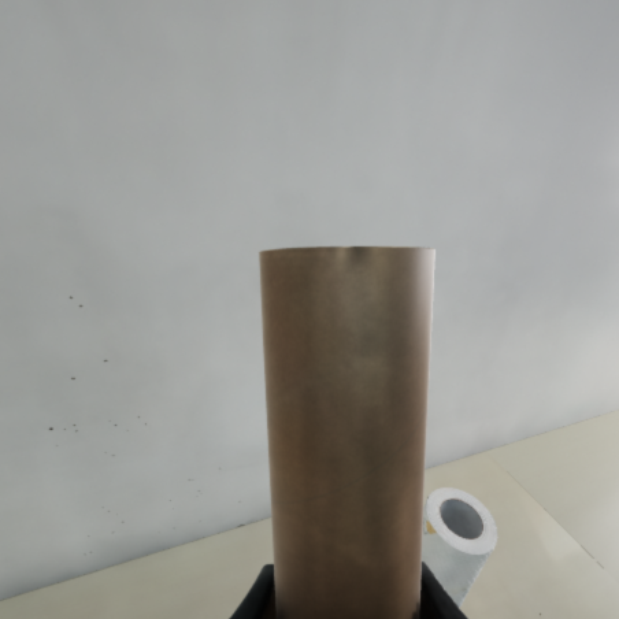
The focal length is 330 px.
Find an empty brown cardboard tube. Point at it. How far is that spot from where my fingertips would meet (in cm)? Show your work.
Where the fingertips would meet: pixel (346, 587), depth ≈ 12.8 cm
Empty brown cardboard tube: pixel (375, 419), depth ≈ 8.2 cm
Ahead = object depth − fingertip depth = 8.2 − 12.8 = -4.6 cm
Right of the fingertips ≈ 0.6 cm
Down from the fingertips ≈ -7.8 cm
Straight-line distance = √(ahead² + right² + down²) = √((-4.6)² + 0.6² + (-7.8)²) = 9.1 cm
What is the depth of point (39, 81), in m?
0.25
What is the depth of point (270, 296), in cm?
8.5
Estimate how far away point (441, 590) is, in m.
0.11
